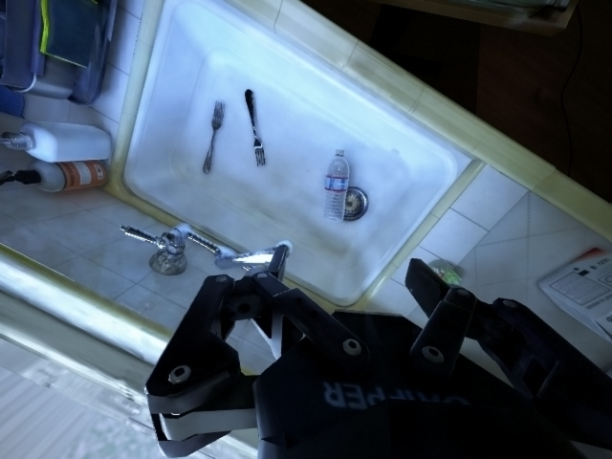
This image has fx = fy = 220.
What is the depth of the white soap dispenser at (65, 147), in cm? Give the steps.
Physical span ≈ 8.3 cm
Endpoints: (64, 161), (67, 123)
Span in the image = √((67 − 64)² + (161 − 123)²) = 38 px
Depth = focal length × physical span ÷ span in the image = 220 × 8.3 ÷ 38 = 48.1 cm
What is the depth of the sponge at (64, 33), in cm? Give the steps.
Physical span ≈ 8.5 cm
Endpoints: (43, 33), (93, 34)
Span in the image = √((93 − 43)² + (34 − 33)²) = 50 px
Depth = focal length × physical span ÷ span in the image = 220 × 8.5 ÷ 50 = 37.4 cm
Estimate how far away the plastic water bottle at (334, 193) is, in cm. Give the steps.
Physical span ≈ 18.9 cm
Endpoints: (331, 221), (340, 155)
Span in the image = √((340 − 331)² + (221 − 155)²) = 67 px
Depth = focal length × physical span ÷ span in the image = 220 × 18.9 ÷ 67 = 62.1 cm
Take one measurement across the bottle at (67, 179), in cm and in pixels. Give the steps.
Physical span ≈ 6.1 cm
Endpoints: (67, 161), (67, 190)
Span in the image = 190 − 161 = 29 px
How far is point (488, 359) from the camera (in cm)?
62.7
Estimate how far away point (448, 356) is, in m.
0.070
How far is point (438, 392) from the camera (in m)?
0.065
